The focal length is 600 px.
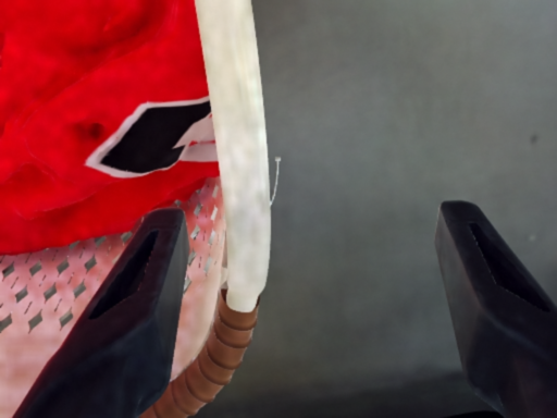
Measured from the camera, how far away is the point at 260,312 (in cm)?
36.0

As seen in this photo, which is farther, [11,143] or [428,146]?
[428,146]

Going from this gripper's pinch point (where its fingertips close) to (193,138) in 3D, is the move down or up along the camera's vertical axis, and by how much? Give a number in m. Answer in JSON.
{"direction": "up", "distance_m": 0.021}

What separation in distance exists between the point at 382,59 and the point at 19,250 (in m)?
0.184

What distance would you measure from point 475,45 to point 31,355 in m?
0.226

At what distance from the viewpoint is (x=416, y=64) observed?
10.95 inches

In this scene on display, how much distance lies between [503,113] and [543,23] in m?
0.044

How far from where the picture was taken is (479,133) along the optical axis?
294 mm

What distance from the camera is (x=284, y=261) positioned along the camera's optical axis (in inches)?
13.37

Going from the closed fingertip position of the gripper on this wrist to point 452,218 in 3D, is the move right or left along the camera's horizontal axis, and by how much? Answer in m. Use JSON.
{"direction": "right", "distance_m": 0.020}

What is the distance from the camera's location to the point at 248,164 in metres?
0.115

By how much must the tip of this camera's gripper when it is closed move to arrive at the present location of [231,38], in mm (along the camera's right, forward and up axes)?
(-14, 8, 27)

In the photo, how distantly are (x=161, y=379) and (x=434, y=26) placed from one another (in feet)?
0.762

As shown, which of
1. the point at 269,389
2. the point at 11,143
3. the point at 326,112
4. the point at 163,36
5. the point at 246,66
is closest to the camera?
the point at 246,66

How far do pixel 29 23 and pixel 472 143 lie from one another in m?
0.205

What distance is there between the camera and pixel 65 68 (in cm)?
20.2

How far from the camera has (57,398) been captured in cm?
6.4

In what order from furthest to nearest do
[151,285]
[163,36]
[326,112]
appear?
[326,112] → [163,36] → [151,285]

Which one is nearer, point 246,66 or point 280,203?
point 246,66

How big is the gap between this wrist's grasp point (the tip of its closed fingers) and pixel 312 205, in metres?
0.224

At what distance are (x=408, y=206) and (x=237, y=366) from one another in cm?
17.5

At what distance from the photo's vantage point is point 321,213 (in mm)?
322

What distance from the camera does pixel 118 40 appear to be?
0.197 meters

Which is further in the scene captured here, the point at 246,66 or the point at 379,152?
the point at 379,152

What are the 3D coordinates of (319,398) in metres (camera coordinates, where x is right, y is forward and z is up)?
(0.027, 0.396, -0.125)

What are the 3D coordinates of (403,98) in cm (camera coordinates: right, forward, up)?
(5.9, 28.7, 5.3)

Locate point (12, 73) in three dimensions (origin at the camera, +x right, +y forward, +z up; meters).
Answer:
(-0.090, 0.203, 0.046)
